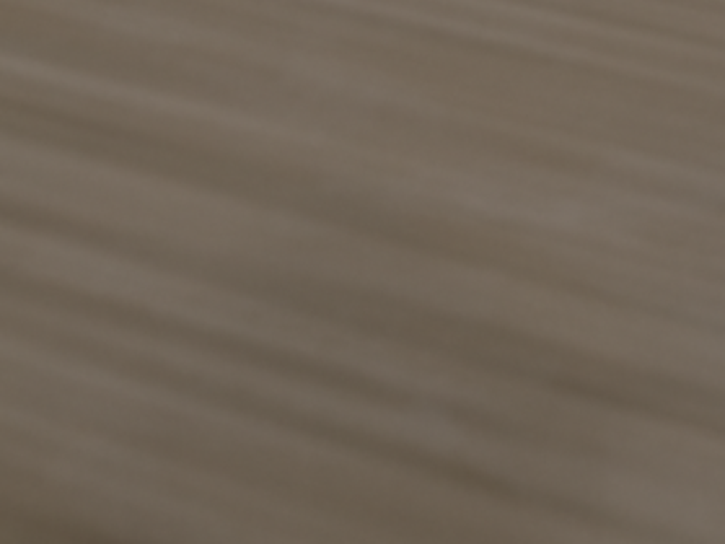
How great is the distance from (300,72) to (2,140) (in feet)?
0.096

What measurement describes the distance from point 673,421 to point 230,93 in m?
0.059

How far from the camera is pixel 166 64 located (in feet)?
0.560

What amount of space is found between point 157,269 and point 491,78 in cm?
3.9

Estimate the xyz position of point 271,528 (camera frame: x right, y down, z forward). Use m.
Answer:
(-0.007, 0.020, 0.129)

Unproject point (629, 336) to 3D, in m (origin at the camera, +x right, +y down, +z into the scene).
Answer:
(0.022, 0.005, 0.140)

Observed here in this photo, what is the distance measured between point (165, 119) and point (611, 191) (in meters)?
0.044

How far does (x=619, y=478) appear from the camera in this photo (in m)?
0.129

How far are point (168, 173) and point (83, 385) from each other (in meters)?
0.026

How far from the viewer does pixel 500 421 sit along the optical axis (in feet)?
0.441

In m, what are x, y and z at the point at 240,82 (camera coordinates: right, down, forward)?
(-0.012, -0.019, 0.168)

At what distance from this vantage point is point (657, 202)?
0.494ft

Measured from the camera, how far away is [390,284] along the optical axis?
14.6 centimetres

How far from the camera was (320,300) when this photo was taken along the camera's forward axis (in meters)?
0.146

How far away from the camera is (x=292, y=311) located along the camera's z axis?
0.476ft

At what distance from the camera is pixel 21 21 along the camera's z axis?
0.178 metres

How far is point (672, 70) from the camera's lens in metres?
0.163

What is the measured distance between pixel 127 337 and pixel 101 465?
1.3cm
